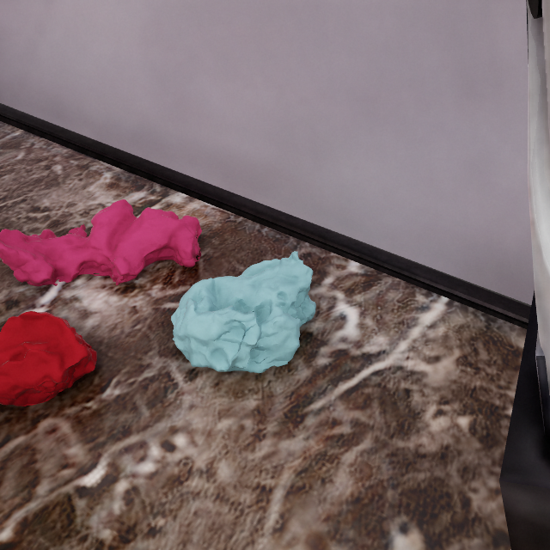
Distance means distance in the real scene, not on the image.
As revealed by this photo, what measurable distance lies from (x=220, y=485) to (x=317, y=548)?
1.57 inches

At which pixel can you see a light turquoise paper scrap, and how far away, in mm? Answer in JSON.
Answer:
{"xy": [257, 302], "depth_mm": 253}

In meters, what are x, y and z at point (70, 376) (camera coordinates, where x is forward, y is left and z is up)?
(0.236, 0.080, -0.040)

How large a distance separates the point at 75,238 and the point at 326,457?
169 mm

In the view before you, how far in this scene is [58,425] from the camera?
0.23 m

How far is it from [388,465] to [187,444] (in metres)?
0.07

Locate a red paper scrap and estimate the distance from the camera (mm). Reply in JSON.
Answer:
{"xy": [44, 343], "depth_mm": 229}

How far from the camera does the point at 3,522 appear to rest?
20.0 centimetres

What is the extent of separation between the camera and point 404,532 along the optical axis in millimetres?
198

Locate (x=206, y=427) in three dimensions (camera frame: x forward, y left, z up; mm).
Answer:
(230, 26, -58)

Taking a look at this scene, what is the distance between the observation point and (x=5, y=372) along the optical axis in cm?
22.4

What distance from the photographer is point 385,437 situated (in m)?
0.23

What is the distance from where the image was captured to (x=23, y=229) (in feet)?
1.09

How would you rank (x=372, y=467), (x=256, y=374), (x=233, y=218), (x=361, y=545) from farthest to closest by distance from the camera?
1. (x=233, y=218)
2. (x=256, y=374)
3. (x=372, y=467)
4. (x=361, y=545)

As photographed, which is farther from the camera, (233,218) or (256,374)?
(233,218)

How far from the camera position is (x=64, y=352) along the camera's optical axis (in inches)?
9.17

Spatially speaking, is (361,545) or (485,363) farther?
(485,363)

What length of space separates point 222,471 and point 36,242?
0.15 meters

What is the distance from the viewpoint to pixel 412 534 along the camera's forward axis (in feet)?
0.65
